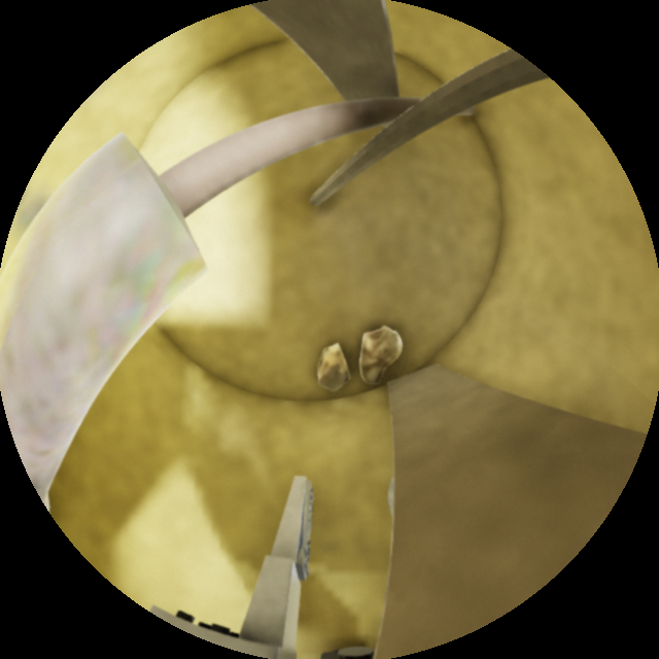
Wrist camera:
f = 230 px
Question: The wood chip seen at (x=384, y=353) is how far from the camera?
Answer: about 142 mm

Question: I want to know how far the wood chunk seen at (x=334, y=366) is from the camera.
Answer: about 147 mm

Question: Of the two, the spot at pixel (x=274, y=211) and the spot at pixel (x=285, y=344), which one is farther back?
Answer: the spot at pixel (x=285, y=344)

